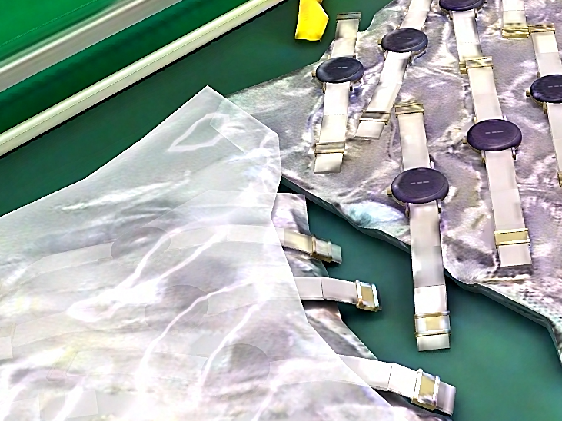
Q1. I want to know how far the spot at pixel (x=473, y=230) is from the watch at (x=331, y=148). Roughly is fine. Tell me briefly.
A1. About 13 centimeters, straight-line.

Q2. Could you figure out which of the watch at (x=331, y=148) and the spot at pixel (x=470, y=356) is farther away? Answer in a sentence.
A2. I'd go with the watch at (x=331, y=148).

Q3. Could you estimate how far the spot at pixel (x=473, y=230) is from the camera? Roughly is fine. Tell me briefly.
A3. Roughly 60 centimeters from the viewpoint.

